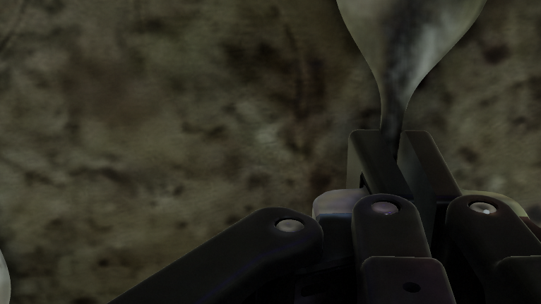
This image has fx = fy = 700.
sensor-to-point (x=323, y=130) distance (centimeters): 18.1
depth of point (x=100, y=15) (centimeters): 16.6
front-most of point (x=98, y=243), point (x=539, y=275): point (x=539, y=275)
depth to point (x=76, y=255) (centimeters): 19.4
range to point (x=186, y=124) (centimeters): 17.8
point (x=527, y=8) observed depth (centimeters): 17.0
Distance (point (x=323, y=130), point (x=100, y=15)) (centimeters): 6.2
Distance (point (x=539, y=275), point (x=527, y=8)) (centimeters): 9.0
